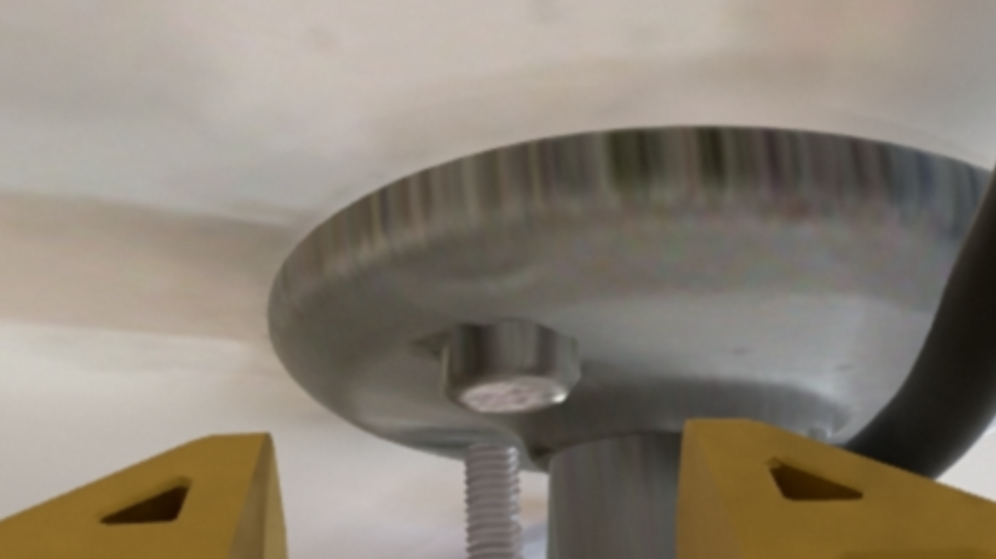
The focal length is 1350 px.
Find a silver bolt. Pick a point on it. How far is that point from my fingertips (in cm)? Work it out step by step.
Where the fingertips would meet: pixel (479, 466), depth ~ 9.6 cm
Silver bolt: pixel (515, 380), depth ~ 10.6 cm
Ahead = object depth - fingertip depth = 10.6 - 9.6 = 1.0 cm
Right of the fingertips ~ 0.3 cm
Down from the fingertips ~ -0.4 cm
Straight-line distance = sqrt(ahead**2 + right**2 + down**2) = sqrt(1.0**2 + 0.3**2 + (-0.4)**2) = 1.1 cm
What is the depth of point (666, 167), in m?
0.096
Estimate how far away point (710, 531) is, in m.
0.083
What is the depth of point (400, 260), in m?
0.104
